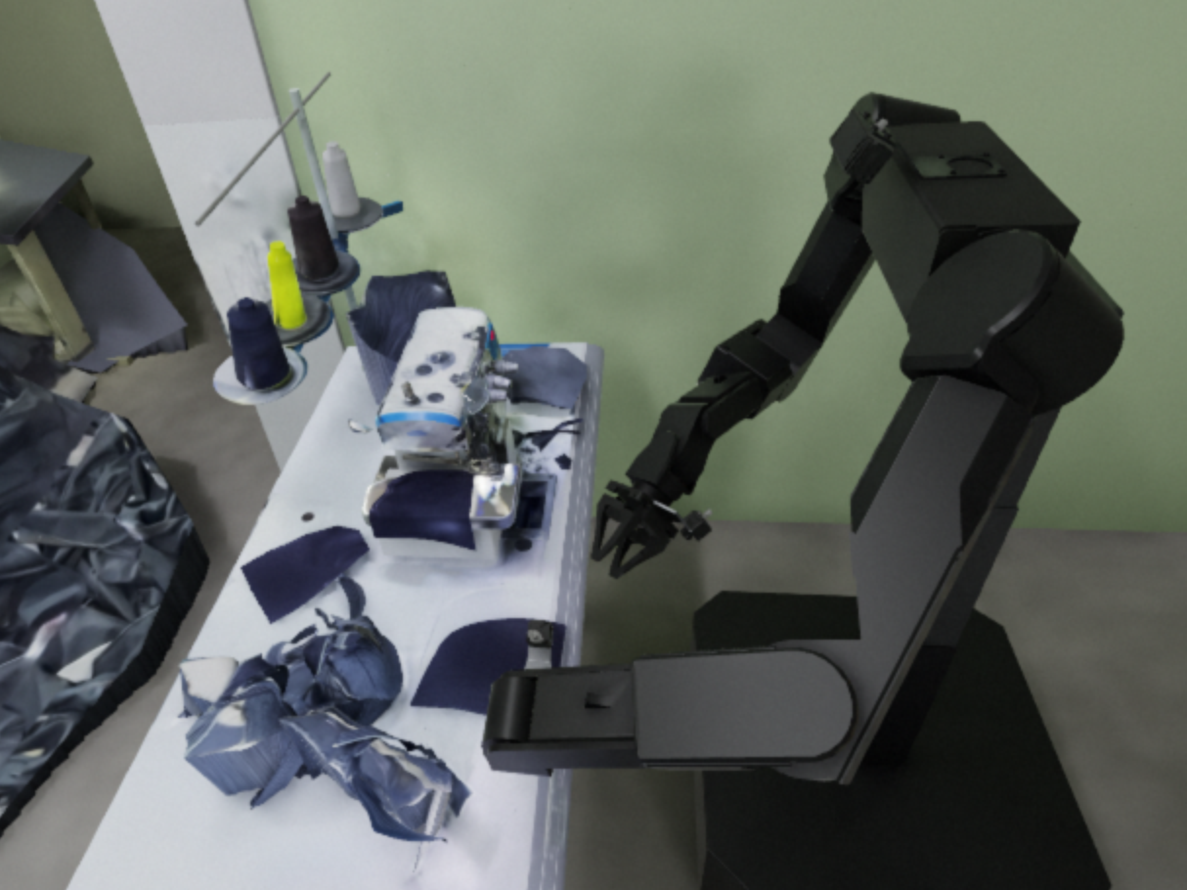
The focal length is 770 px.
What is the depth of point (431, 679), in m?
0.98
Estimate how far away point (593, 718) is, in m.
0.66
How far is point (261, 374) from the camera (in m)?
1.07
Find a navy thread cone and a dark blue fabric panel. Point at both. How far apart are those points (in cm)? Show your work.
Navy thread cone: at (263, 358), depth ≈ 105.6 cm
Dark blue fabric panel: at (300, 564), depth ≈ 116.1 cm
Offset across the image ≈ 29.7 cm
Depth offset = 116.1 - 105.6 = 10.5 cm
Distance = sqrt(offset across the image^2 + depth offset^2) = sqrt(29.7^2 + 10.5^2) = 31.5 cm
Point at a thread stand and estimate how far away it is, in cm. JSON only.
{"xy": [315, 321], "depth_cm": 120.5}
